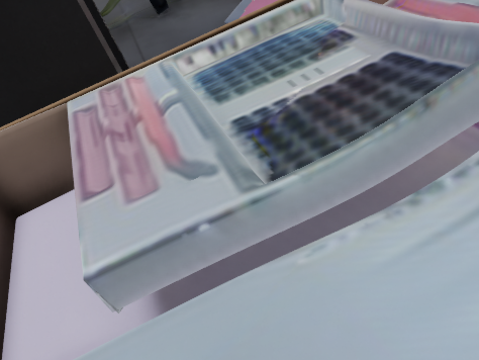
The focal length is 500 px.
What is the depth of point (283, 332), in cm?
12.1
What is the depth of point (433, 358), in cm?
10.2
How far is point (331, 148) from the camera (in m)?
0.163
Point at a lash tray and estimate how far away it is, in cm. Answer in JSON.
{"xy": [186, 126], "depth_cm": 18.7}
